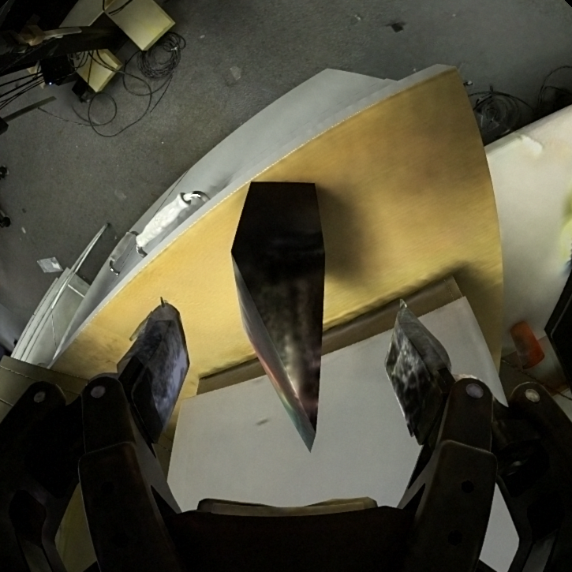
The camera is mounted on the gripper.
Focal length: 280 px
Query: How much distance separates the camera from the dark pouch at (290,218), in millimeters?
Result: Maybe 148 mm.
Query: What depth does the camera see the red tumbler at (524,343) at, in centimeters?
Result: It's roughly 55.0 cm from the lens.
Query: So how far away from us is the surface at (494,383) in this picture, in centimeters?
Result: 13.9 cm or so.
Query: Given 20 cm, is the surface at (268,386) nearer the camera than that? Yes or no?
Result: no
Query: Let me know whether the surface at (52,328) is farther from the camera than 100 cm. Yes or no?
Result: yes
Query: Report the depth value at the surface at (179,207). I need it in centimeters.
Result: Estimated at 28.4 cm.
